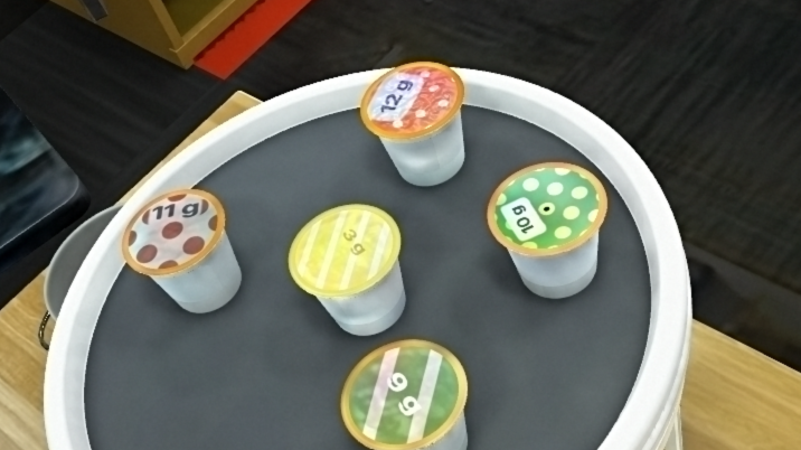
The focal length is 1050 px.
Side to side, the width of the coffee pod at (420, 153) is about 5 cm.
